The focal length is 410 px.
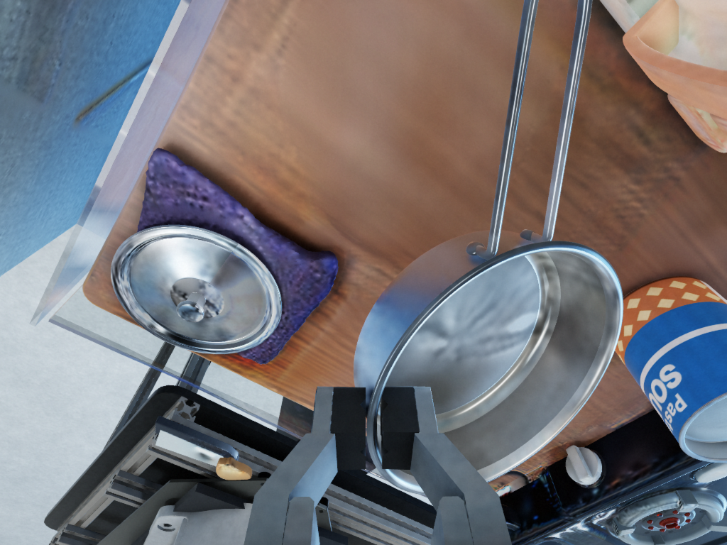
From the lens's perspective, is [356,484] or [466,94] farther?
[356,484]

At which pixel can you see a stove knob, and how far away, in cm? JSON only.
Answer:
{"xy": [582, 470], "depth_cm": 32.7}

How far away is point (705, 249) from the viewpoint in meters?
0.240

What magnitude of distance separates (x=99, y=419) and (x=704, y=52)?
69.81 inches

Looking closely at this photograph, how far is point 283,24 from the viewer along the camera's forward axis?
0.177 metres

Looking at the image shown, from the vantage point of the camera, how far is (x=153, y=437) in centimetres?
38.1

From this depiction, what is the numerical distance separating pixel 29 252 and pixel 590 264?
0.463 meters

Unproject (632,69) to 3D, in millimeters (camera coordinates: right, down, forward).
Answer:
(121, -92, 186)

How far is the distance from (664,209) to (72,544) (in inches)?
25.98

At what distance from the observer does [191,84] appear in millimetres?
190

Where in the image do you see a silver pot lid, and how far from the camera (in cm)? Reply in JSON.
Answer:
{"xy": [218, 314], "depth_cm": 24.9}

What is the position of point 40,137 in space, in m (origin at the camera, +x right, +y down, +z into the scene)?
(-0.220, -0.092, 0.281)

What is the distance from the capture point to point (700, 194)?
0.724 ft

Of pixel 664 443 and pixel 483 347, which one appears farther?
pixel 664 443

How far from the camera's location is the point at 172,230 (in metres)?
0.215

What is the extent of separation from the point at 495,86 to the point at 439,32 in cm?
3.6

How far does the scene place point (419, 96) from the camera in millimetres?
193

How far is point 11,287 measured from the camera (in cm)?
111.7

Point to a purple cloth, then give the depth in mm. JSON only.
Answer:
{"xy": [194, 199], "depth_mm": 211}

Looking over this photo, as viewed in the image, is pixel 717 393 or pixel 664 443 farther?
pixel 664 443
